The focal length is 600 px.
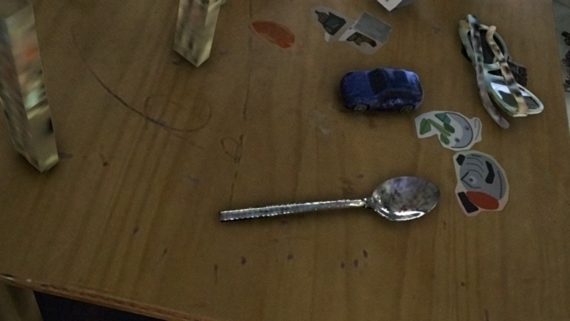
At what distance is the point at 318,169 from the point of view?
1.468 feet

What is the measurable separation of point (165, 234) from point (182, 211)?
0.81 inches

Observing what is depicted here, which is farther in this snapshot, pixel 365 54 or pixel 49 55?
pixel 365 54

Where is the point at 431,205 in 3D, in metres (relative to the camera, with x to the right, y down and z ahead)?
(0.107, 0.033, 0.437)

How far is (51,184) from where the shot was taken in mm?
391

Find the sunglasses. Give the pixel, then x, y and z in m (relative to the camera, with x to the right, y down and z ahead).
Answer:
(511, 100), at (0.194, -0.052, 0.510)

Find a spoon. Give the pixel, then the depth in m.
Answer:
[404,207], 0.444 m

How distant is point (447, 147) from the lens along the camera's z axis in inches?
19.21

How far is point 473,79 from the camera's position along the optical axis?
1.758 ft

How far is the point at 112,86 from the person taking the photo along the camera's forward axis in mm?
441

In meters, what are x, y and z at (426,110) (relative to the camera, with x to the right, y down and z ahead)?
(0.120, -0.042, 0.503)

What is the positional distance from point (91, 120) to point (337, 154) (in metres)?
0.183

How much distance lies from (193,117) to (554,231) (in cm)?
29.7

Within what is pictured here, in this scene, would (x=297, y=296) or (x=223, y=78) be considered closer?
(x=297, y=296)

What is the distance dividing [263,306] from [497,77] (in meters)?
0.300

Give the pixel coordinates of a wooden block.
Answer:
(201, 22)

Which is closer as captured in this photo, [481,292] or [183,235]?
[183,235]

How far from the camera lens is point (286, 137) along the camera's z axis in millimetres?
455

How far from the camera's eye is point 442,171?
47.5 cm

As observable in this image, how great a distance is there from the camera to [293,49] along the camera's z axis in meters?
0.502
